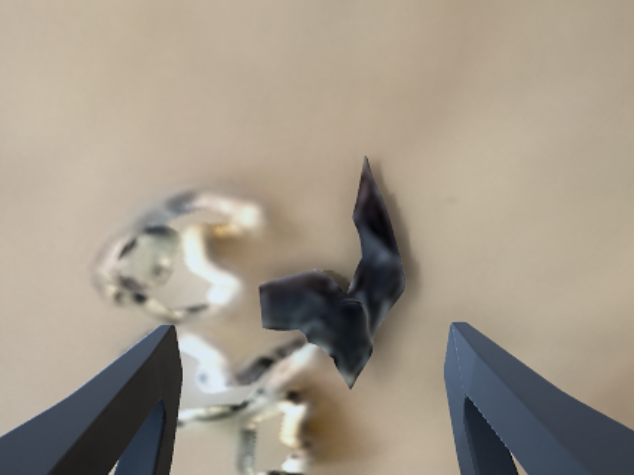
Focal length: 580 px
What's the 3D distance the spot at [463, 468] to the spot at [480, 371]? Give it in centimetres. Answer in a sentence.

The actual distance between the spot at [463, 468] and the spot at [480, 371] is close to 2.3 centimeters.

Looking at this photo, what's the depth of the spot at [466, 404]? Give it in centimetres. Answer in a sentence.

The spot at [466, 404] has a depth from the camera of 10.6 centimeters.

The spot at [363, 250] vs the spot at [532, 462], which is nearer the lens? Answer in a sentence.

Of the spot at [532, 462] and the spot at [363, 250], the one nearer the lens is the spot at [532, 462].

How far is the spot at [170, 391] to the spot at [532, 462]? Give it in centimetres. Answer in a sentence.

A string stretched from the spot at [170, 391] to the spot at [532, 462] would measure 6.5 centimeters.

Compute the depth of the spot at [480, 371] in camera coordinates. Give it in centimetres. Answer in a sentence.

The spot at [480, 371] has a depth from the camera of 9.5 centimeters.

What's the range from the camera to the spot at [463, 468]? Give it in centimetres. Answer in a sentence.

The scene depth at the spot at [463, 468] is 10.6 centimeters.

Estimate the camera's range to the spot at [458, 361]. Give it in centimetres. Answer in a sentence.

The spot at [458, 361] has a depth from the camera of 10.9 centimeters.

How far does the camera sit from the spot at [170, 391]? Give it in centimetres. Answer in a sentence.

The range from the camera to the spot at [170, 391] is 10.9 centimeters.

